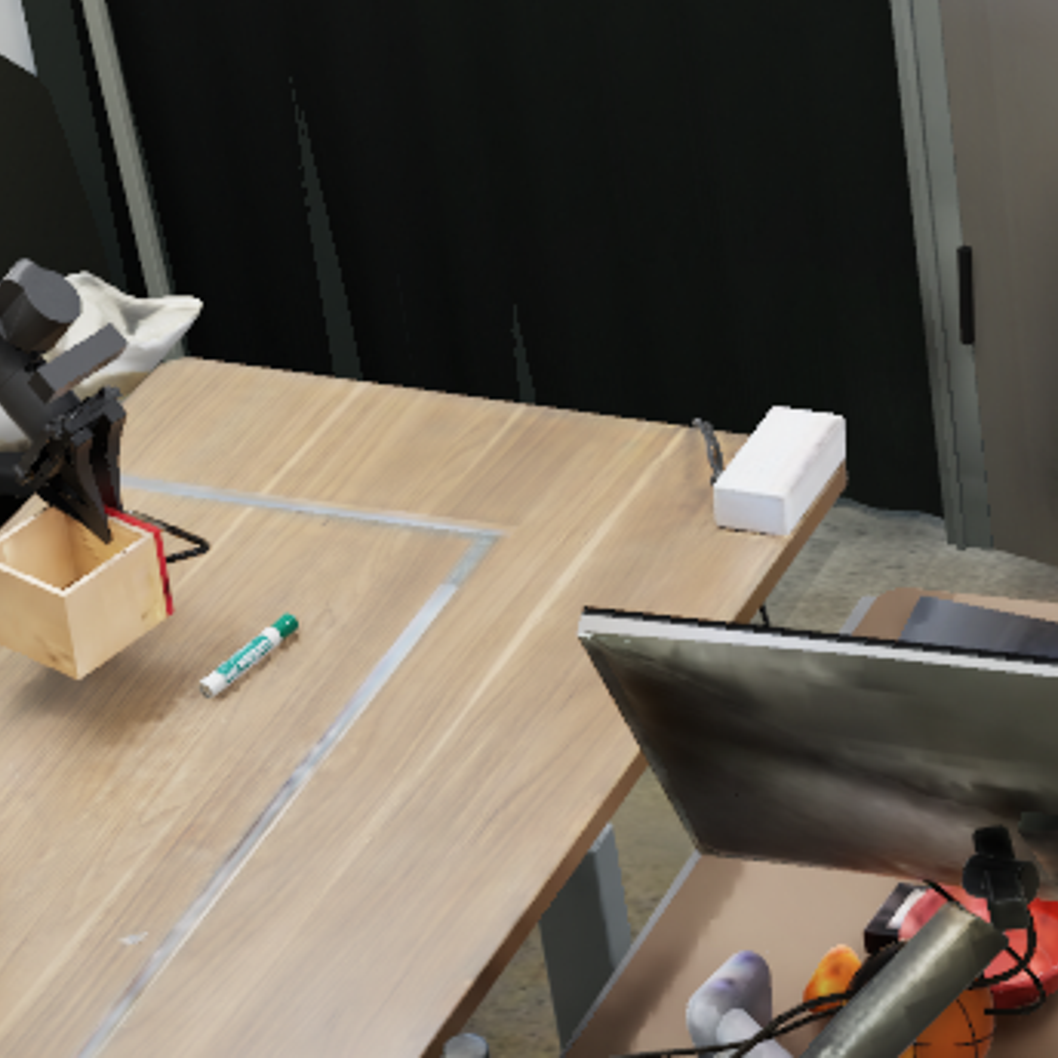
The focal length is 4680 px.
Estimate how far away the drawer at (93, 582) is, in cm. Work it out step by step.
Physical size ≈ 14.5 cm
Endpoints: (43, 507), (131, 640)
Apparent size = √((131 - 43)² + (640 - 507)²) = 159 px
Depth = focal length × physical size / apparent size = 4680 × 14.5 / 159 = 426.8 cm
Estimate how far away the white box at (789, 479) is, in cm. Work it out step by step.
Physical size ≈ 8.0 cm
Endpoints: (744, 445), (814, 498)
Apparent size = √((814 - 744)² + (498 - 445)²) = 88 px
Depth = focal length × physical size / apparent size = 4680 × 8.0 / 88 = 425.5 cm
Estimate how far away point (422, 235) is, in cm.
587.2
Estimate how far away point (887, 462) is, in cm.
575.5
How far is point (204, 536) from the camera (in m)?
4.305
